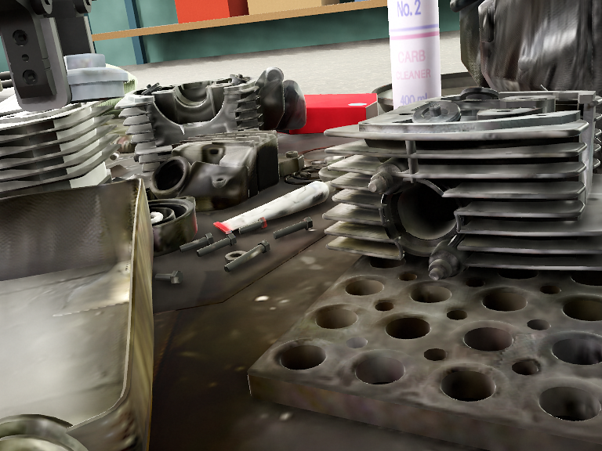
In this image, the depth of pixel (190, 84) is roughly 738 mm.
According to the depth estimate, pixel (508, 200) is 308 mm from the camera.
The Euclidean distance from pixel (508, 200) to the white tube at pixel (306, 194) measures 206 mm.
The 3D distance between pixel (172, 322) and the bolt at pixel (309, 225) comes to 139 mm.
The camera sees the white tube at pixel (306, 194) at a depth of 489 mm.
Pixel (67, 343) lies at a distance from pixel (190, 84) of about 480 mm.
